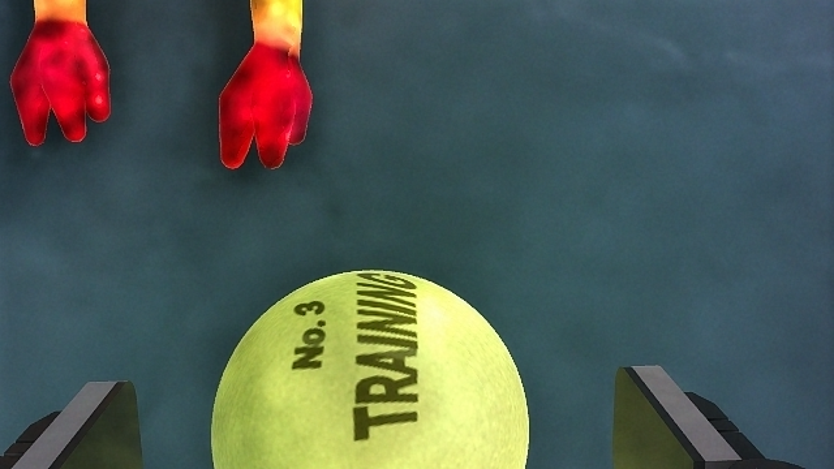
### For pointing straight at the yellow rubber chicken @ (280, 95), is the needed shift up or down in the camera frame?
up

### Which way, and how far, should the hand shift sideways to be centered on the point at (415, 304) in cm? Positive means right.
0.7

### fingertips to the point at (402, 315), full move in tool frame pls
(Unit: cm) Count right and up and forward as positive.
(0.4, 1.6, 0.5)

### The yellow rubber chicken @ (280, 95): left or right of the hand?
left

### what's the in-plane offset to the point at (34, 30) from the tool tip's line
(Unit: cm) Positive means right and up.
(-8.1, 7.0)

### Operator here: in the gripper camera, should I jog up or down to aim at the point at (415, 304)?
up

